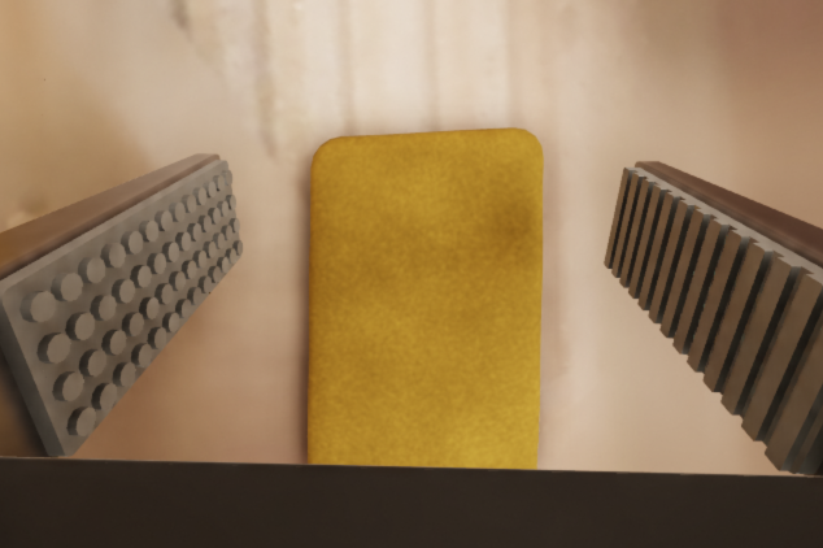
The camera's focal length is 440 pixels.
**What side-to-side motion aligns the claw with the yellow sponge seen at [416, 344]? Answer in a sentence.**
Compared with the fingertips, the yellow sponge seen at [416, 344] sits off to the side by 0.2 cm left.

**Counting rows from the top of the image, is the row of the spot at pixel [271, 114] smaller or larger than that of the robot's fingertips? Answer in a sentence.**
The row number is smaller for the spot at pixel [271, 114].

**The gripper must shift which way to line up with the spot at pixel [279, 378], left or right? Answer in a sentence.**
Relative to the end effector, the spot at pixel [279, 378] falls on the left.

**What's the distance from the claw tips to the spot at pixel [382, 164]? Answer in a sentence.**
The distance from the fingertips to the spot at pixel [382, 164] is 2.9 cm.

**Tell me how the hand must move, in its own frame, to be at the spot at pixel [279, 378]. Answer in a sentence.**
Using the gripper's own axes, the move from the fingertips to the spot at pixel [279, 378] is 4.7 cm left, 6.9 cm down and 1.6 cm forward.

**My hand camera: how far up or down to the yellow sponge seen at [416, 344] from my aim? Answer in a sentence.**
In the wrist view, the vertical jog that puts the tool tip in line with the yellow sponge seen at [416, 344] is 4.7 cm down.

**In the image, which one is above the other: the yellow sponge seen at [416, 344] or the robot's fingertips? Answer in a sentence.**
The robot's fingertips appear above the yellow sponge seen at [416, 344] in the image.

